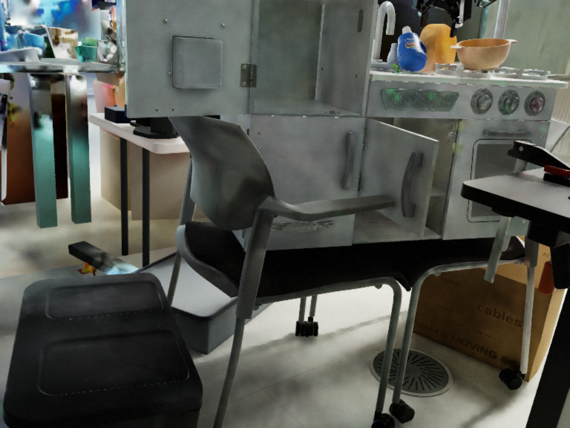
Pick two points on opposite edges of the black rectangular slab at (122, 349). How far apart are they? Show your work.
Actual span ≈ 34.6 cm
Edge pixels: (11, 356), (186, 345)
Span in the image = √((186 − 11)² + (356 − 345)²) = 175 px
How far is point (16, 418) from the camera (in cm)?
91.8
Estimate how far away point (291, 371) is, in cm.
159.3
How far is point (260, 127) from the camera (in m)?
1.078
